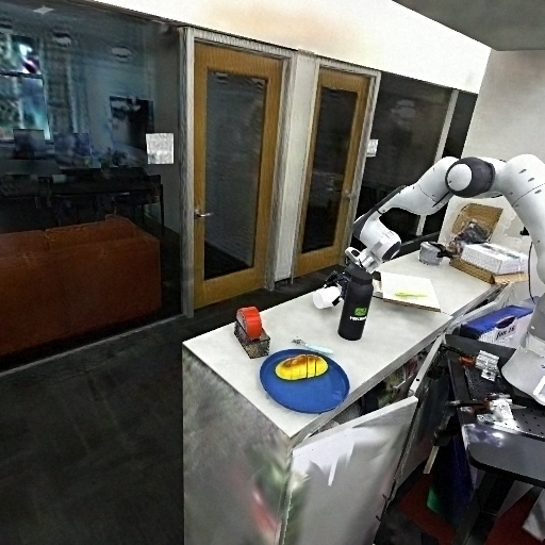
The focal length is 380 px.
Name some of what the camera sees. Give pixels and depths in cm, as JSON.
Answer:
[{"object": "white notepad", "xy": [419, 286], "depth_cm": 160.7}, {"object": "red tape roll", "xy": [250, 318], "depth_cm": 112.4}, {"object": "blue plate", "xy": [303, 400], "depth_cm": 96.6}, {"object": "white cup", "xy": [319, 300], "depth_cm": 138.6}, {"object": "black bottle", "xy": [350, 314], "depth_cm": 120.6}]

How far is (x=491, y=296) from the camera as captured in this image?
72.14 inches

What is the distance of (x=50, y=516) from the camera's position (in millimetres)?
1661

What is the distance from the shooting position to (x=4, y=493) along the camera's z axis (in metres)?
1.738

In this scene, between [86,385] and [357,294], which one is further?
[86,385]

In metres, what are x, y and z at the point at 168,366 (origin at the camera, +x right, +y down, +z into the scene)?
(-0.731, 0.663, 2.654)

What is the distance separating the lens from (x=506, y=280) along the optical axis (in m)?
1.774

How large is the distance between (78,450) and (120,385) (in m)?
0.507

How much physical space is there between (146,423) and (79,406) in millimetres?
437

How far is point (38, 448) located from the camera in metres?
1.966

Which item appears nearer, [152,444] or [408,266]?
[408,266]

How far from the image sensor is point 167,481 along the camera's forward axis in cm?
186.2

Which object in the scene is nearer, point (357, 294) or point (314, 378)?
point (314, 378)

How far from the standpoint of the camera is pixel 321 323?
1.333 meters

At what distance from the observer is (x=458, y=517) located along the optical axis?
1.742 metres

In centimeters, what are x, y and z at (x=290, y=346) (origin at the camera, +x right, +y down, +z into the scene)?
(5.5, 23.3, 118.4)

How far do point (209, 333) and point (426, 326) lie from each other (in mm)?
784

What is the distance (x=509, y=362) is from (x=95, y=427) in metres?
2.075
